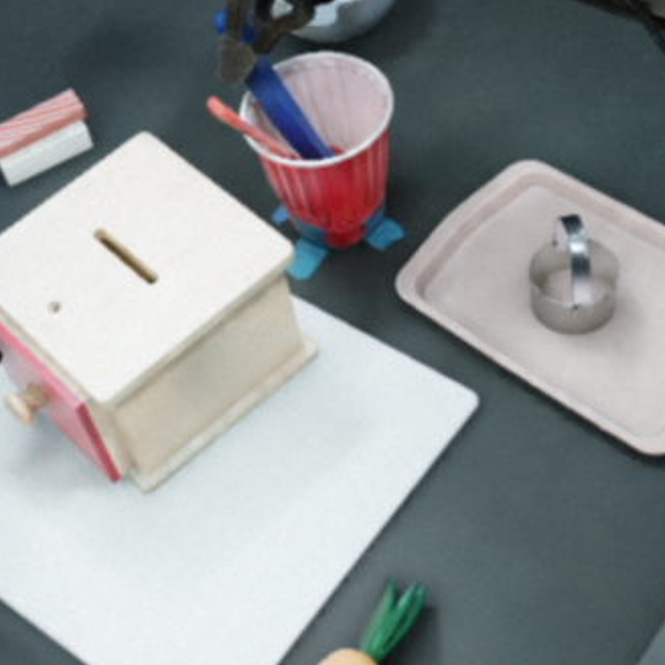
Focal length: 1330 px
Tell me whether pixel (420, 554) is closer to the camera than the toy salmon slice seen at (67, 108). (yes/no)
Yes.
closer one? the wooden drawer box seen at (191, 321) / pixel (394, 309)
The wooden drawer box seen at (191, 321).
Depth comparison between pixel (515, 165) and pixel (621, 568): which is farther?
Pixel (515, 165).
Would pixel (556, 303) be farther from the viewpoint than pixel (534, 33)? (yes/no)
No.
